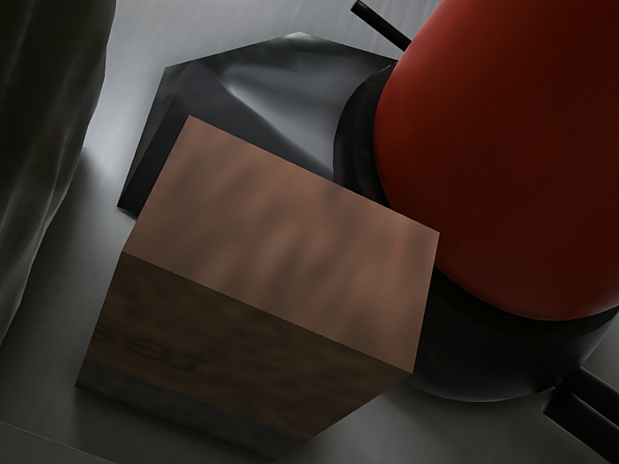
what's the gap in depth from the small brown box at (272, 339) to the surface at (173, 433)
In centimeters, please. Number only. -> 5.9
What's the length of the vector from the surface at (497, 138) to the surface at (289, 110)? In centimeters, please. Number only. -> 8.5
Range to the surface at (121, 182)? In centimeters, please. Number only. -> 23.6
